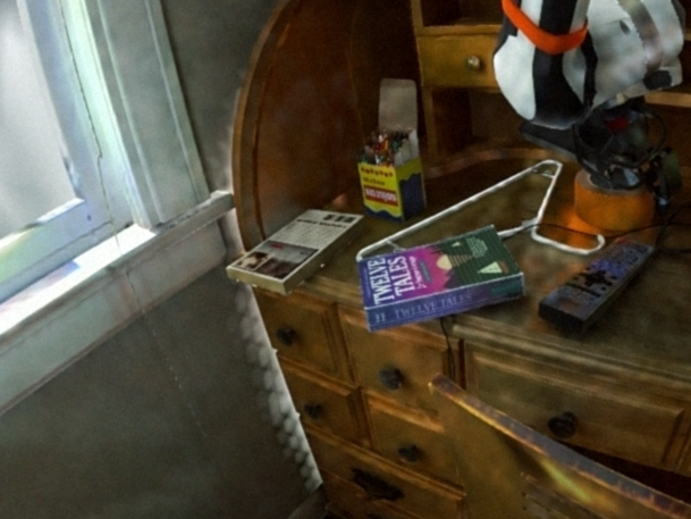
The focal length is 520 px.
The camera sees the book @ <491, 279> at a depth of 51.1 centimetres.
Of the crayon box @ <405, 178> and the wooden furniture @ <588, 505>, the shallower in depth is the wooden furniture.
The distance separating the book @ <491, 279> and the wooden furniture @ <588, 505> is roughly 26.1 centimetres.
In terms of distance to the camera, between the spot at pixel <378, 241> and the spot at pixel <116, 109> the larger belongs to the spot at pixel <378, 241>.
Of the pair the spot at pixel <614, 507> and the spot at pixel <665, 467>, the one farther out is the spot at pixel <665, 467>.
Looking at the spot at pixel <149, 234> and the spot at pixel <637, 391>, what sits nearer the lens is the spot at pixel <637, 391>.
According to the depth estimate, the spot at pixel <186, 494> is 79.1 centimetres from the camera.
